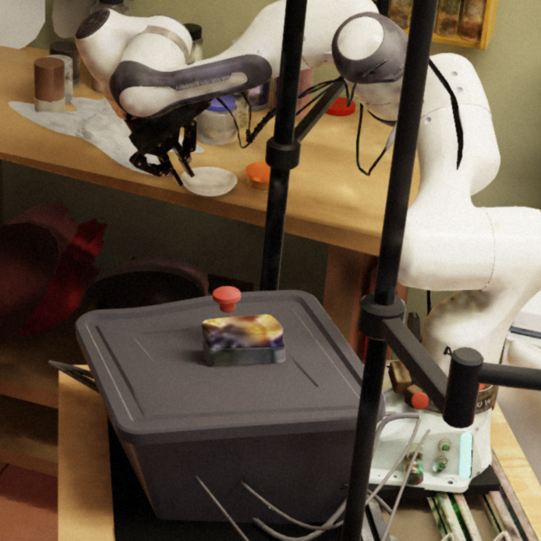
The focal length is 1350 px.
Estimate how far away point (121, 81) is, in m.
2.059
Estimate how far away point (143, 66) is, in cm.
205.6
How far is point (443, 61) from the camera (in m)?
1.887
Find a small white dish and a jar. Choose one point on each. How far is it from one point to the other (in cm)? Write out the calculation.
Small white dish: pixel (209, 182), depth: about 242.1 cm
Jar: pixel (44, 79), depth: about 261.0 cm
Offset in the image plane: about 39.0 cm
Depth offset = 261.0 - 242.1 = 18.9 cm
Distance = sqrt(offset in the image plane^2 + depth offset^2) = sqrt(39.0^2 + 18.9^2) = 43.3 cm
